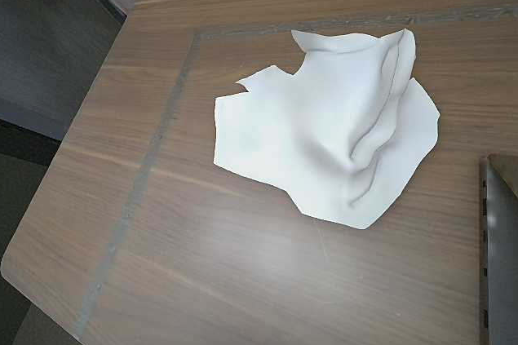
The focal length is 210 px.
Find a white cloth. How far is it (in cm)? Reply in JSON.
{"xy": [345, 112], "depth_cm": 16.7}
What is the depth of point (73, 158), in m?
0.37
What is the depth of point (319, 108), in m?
0.19
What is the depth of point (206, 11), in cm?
37.9
